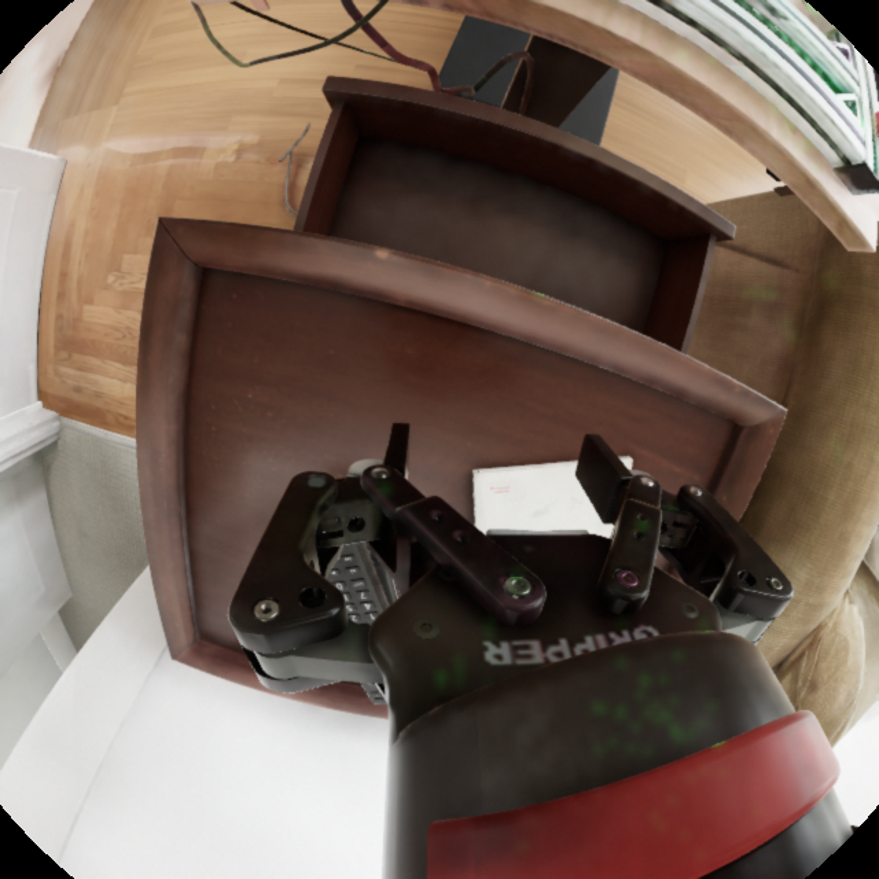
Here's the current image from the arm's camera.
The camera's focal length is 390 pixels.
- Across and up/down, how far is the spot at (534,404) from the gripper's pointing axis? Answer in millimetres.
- Go 45 mm right and 21 mm down.
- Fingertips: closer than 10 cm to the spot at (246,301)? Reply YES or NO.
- NO
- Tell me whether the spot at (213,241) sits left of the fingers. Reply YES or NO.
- YES
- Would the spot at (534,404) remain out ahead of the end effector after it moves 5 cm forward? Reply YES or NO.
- YES
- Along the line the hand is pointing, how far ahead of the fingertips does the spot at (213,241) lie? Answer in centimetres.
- 8.3 cm or so.
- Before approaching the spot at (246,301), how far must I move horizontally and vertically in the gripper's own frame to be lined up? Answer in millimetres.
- Go 151 mm left and 55 mm up.
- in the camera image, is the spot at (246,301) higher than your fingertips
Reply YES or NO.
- YES.
